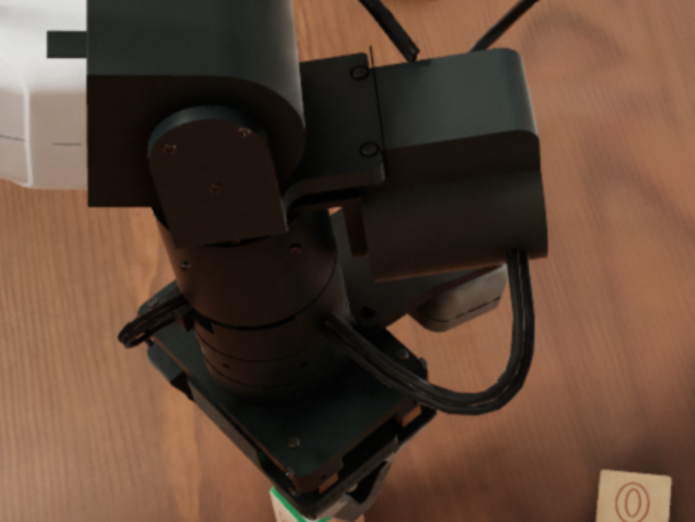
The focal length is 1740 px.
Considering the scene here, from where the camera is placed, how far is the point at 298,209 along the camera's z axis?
0.557 meters

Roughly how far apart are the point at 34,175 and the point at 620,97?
0.473 meters

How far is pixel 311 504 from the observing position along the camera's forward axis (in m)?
0.638

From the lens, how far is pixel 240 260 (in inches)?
22.05

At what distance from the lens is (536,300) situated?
846mm

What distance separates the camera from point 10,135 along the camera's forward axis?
0.502 meters

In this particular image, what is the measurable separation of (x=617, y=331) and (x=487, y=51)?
0.299 metres

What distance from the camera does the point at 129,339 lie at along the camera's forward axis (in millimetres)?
605

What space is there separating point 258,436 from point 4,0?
0.669 feet

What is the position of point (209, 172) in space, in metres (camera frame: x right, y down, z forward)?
(-0.040, -0.026, 0.511)

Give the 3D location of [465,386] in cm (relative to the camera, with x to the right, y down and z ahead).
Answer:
(5.5, 5.9, 81.9)

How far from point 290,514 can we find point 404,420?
12.2 centimetres

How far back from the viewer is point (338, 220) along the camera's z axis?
673 millimetres

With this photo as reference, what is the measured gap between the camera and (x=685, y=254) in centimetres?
85.5

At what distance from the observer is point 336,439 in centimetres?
62.9

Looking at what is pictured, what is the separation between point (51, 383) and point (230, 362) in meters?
0.245

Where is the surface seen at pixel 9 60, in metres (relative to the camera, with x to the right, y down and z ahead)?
(-0.094, -0.056, 0.486)
